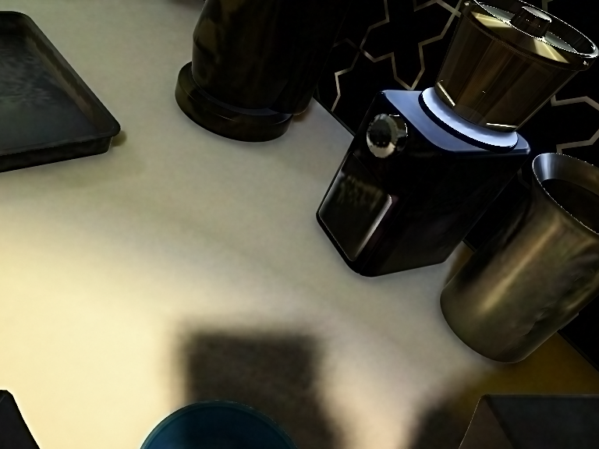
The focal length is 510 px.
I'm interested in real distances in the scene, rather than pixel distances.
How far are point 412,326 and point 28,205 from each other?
396 millimetres

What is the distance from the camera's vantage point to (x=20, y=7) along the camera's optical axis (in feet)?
2.372

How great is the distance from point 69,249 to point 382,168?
30.0cm

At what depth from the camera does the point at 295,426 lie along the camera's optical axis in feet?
1.332

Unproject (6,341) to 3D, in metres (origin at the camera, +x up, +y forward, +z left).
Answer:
(-0.088, 0.368, 0.219)

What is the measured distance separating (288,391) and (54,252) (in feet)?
0.779

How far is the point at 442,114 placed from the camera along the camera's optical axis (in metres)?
0.499

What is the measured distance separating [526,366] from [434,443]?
167mm

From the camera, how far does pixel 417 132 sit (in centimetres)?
46.6

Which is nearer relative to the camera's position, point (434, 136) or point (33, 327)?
point (33, 327)

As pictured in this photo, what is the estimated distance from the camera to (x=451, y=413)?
0.471 m

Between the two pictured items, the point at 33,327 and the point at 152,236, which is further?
the point at 152,236

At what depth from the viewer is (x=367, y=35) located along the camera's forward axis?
726mm

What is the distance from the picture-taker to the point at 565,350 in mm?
591

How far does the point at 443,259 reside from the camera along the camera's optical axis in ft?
2.003

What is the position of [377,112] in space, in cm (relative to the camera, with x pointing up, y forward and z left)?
(10.7, 49.7, -7.4)

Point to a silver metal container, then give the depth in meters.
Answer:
(506, 283), 0.489 meters

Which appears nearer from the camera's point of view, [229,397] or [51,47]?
[229,397]

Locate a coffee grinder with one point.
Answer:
(388, 171)
